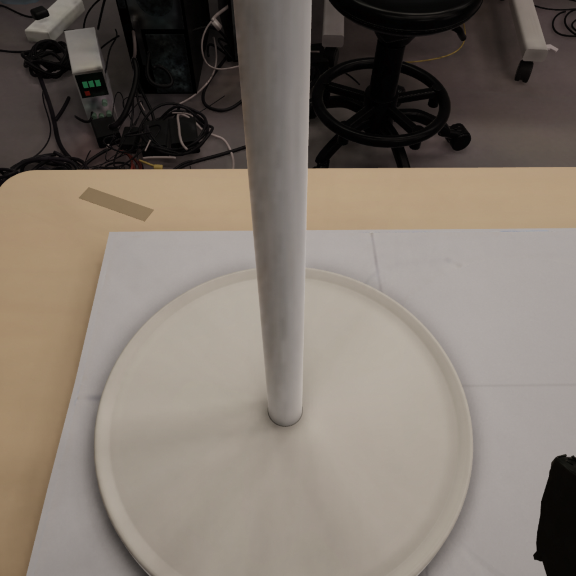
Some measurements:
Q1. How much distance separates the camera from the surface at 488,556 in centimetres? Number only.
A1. 29.0

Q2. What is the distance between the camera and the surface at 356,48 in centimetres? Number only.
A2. 172.6

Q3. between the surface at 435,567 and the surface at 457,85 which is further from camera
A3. surface at 457,85

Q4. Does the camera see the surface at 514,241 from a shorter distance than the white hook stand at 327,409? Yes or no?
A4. No

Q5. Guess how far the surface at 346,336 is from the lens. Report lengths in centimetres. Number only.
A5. 35.4

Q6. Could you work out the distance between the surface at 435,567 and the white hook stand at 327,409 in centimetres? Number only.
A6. 9.6

